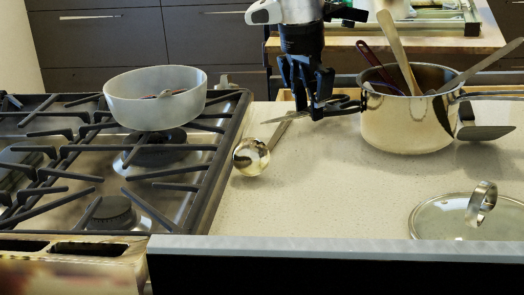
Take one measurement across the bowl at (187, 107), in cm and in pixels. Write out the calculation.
True size ≈ 16.4 cm
Edge pixels: (108, 105), (206, 91)
Size in the image = √((206 − 108)² + (105 − 91)²) = 99 px
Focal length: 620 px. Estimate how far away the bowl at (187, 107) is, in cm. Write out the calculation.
Depth = focal length × true size / size in the image = 620 × 16.4 / 99 = 102.7 cm
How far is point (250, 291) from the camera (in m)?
0.627
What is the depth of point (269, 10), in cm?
99.8
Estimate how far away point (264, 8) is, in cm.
100.0
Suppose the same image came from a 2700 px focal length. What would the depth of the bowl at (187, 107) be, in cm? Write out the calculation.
Depth = focal length × true size / size in the image = 2700 × 16.4 / 99 = 447.3 cm
